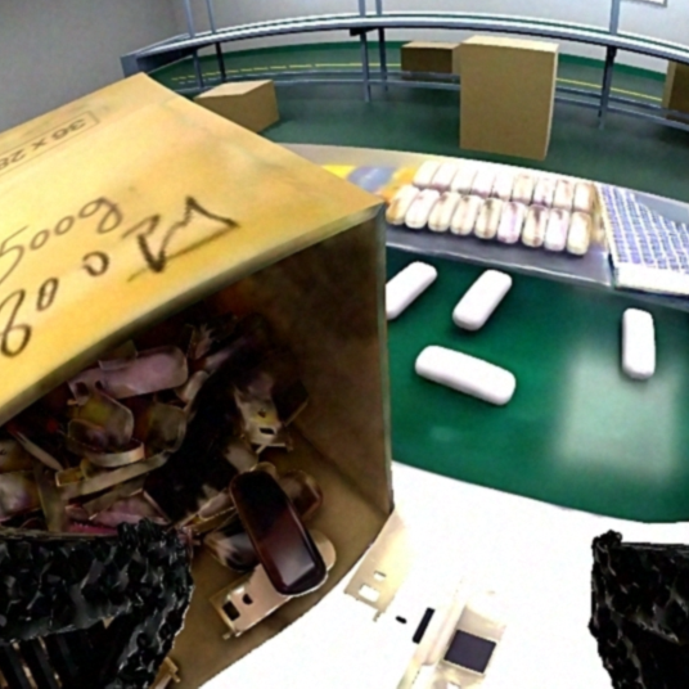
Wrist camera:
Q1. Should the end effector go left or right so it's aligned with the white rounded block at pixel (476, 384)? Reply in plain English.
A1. From what I can see, right.

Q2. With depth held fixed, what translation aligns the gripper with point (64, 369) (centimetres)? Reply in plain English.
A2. 8.4 cm to the left and 3.6 cm up to line up with point (64, 369).

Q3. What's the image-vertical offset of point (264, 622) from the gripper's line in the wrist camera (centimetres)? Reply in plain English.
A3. Move 17.0 cm down.

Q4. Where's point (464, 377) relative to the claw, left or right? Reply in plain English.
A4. Right.

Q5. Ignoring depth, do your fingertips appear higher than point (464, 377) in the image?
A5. No.

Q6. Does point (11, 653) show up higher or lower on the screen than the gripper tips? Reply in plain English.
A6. Point (11, 653) is lower in the photo.

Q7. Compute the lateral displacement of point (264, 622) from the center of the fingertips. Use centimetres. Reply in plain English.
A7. Close to 10.1 cm to the left.

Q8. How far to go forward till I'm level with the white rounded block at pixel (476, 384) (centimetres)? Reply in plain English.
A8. Approximately 33.8 cm.

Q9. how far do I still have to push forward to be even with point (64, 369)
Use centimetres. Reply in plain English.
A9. That'd be 1.9 cm.

